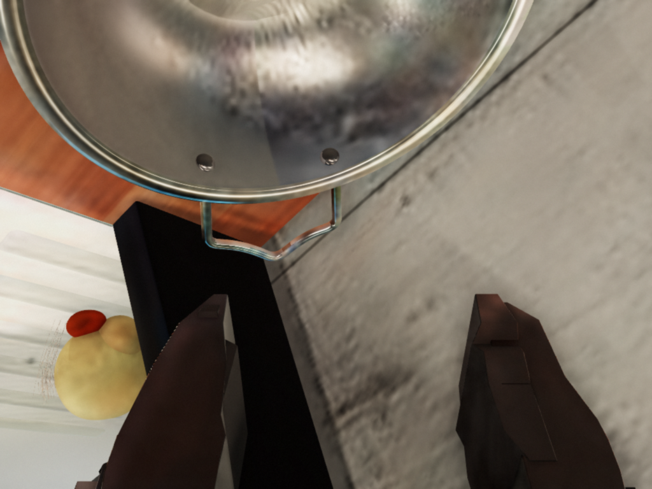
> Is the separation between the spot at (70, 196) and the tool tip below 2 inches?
nope
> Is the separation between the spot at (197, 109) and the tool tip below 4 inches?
yep
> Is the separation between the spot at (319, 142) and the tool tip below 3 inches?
yep
